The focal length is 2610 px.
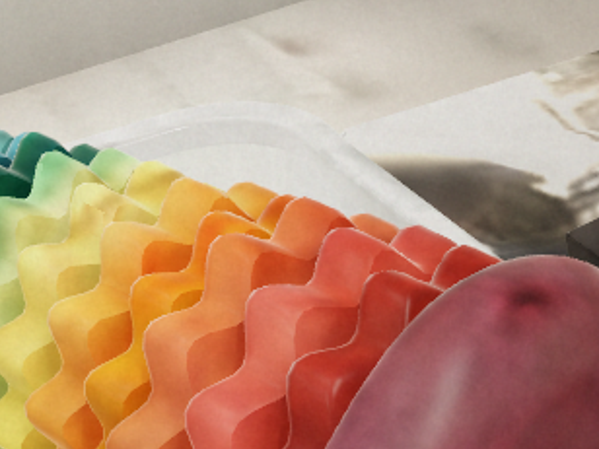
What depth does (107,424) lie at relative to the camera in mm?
738

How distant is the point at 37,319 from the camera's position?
76.8cm

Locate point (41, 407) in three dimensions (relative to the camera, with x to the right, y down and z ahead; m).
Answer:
(-0.074, 0.053, 0.754)

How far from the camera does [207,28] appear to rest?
1.633 metres

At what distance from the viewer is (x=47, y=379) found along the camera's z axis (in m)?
0.767

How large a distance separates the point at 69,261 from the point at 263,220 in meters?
0.058

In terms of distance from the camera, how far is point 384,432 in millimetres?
663

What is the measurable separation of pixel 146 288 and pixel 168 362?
0.028 m

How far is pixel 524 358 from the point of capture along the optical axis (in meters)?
0.675

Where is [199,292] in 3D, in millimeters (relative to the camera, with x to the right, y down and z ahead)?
(-28, 19, 737)

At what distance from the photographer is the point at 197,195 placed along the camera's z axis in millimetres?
772

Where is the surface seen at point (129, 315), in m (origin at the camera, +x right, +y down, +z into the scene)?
(-0.049, 0.026, 0.749)

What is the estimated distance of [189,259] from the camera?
76.0cm

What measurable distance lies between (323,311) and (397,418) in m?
0.054

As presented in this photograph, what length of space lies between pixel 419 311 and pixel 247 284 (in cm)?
5.4

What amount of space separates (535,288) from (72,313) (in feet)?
0.462

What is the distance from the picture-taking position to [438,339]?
26.55 inches
